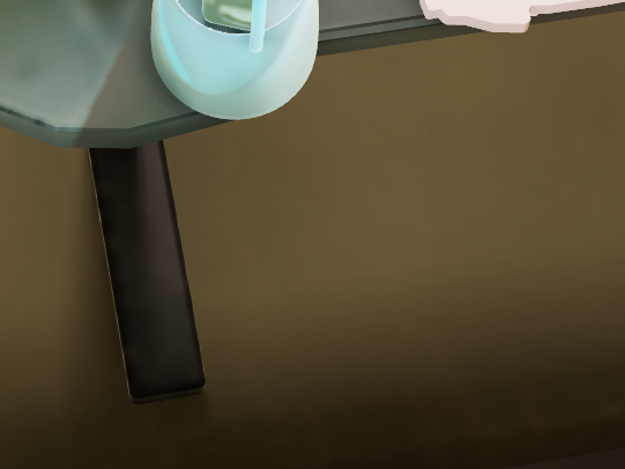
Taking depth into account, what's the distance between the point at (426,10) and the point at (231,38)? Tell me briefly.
Close to 0.4 ft.
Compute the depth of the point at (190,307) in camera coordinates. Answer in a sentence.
The point at (190,307) sits about 6.0 ft away.
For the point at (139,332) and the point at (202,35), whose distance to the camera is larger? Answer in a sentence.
The point at (139,332) is further away.
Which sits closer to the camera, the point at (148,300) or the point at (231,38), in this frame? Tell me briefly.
The point at (231,38), I think.
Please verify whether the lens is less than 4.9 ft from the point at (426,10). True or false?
True
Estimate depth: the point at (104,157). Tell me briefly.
Around 6.1 ft.
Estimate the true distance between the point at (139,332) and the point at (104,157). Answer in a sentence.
That's roughly 0.4 ft.
